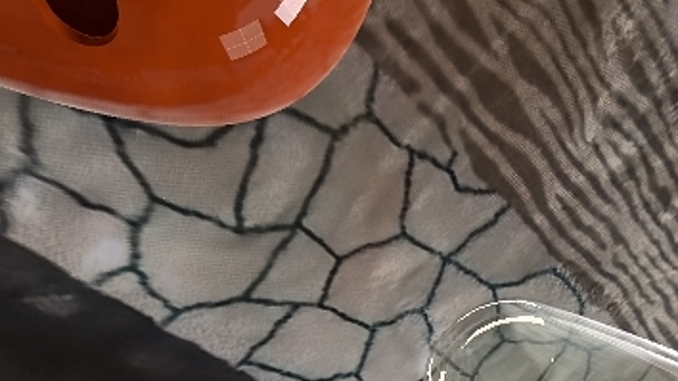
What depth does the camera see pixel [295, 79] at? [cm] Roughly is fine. 8 centimeters.
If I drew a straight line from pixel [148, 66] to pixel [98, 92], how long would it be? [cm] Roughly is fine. 1 centimeter.
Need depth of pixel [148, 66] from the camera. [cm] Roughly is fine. 7 centimeters.
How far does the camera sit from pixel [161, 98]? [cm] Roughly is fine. 7 centimeters.
